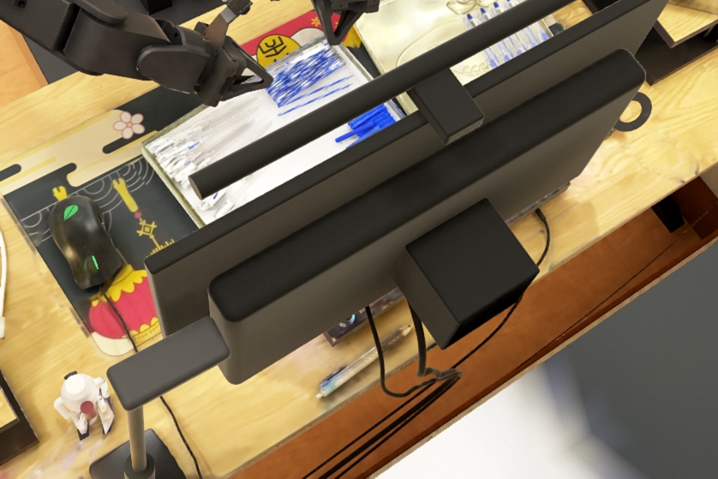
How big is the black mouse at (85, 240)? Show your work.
Real size ≈ 11.8 cm
Edge pixels: (64, 198), (105, 280)
Apparent size = √((105 - 64)² + (280 - 198)²) = 92 px
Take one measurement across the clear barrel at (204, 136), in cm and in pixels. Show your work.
Real size ≈ 13.2 cm
Edge pixels: (172, 155), (259, 106)
Apparent size = √((259 - 172)² + (155 - 106)²) = 100 px
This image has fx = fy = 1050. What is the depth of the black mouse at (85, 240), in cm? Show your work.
Depth = focal length × real size / apparent size = 1050 × 11.8 / 92 = 134.7 cm
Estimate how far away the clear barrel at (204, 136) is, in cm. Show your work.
Depth = focal length × real size / apparent size = 1050 × 13.2 / 100 = 138.6 cm
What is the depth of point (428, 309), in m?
1.046
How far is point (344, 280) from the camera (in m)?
0.987
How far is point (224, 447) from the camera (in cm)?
123.2
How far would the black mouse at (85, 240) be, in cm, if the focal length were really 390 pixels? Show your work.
Depth = focal length × real size / apparent size = 390 × 11.8 / 92 = 50.0 cm
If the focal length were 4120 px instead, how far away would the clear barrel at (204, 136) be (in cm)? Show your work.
Depth = focal length × real size / apparent size = 4120 × 13.2 / 100 = 543.8 cm
